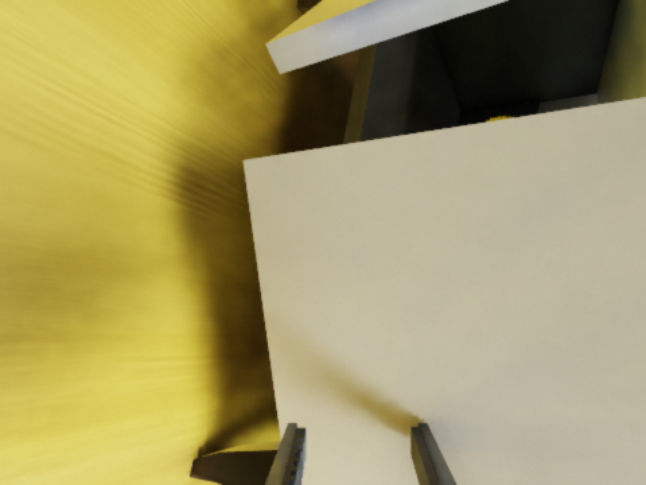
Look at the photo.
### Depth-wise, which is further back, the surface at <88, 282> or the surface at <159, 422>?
surface at <159, 422>

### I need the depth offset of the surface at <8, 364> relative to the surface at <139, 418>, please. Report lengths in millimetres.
-56

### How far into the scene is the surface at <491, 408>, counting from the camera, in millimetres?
108

